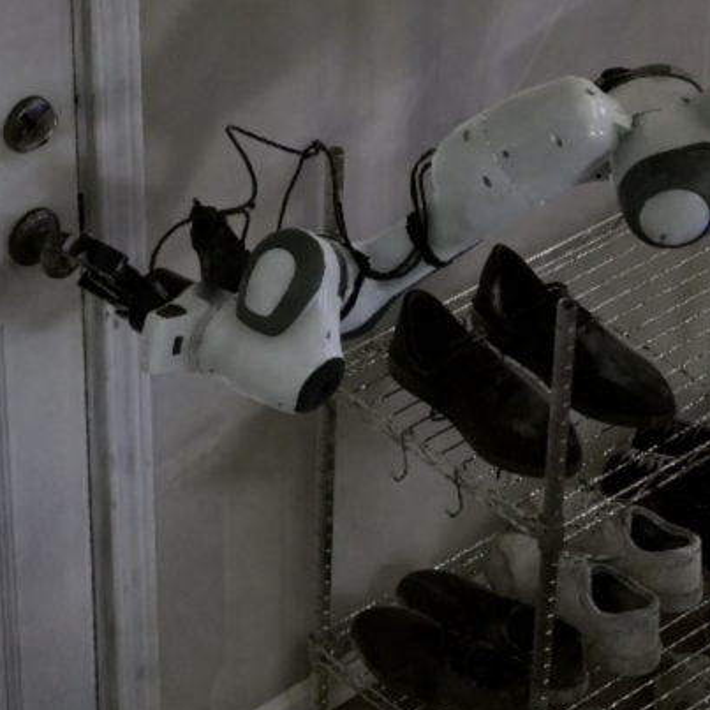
sensor-to-black shoe seen at 390,649 distance:
13.2 feet.
the wire shoe rack seen at 326,436 distance to camera:
12.8 feet.
distance from the spot at 80,207 to the spot at 148,231:
0.4 feet.
the wire shoe rack seen at 326,436 ↔ the black shoe seen at 390,649 distance:
1.0 feet.
the spot at 492,661 to the spot at 450,173 straight line:
3.3 feet.
